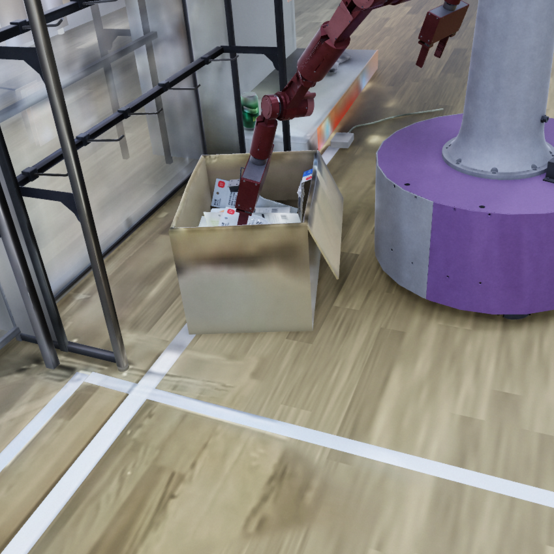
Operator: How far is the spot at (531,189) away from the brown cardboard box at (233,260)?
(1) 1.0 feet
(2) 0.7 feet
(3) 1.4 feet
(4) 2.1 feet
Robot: (4)
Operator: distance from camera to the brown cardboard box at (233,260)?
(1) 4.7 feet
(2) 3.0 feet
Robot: (1)
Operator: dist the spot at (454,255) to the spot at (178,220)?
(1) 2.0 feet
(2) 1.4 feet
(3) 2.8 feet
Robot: (1)
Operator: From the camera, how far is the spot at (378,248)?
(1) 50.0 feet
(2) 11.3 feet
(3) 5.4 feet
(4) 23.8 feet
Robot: (3)
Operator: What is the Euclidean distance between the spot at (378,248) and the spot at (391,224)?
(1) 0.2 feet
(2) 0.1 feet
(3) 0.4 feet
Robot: (3)
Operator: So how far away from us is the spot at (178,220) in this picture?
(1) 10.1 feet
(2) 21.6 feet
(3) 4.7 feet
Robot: (3)
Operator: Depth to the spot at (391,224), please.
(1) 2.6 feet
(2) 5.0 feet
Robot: (2)
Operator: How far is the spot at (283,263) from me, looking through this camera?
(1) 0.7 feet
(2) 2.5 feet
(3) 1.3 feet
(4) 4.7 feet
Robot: (4)
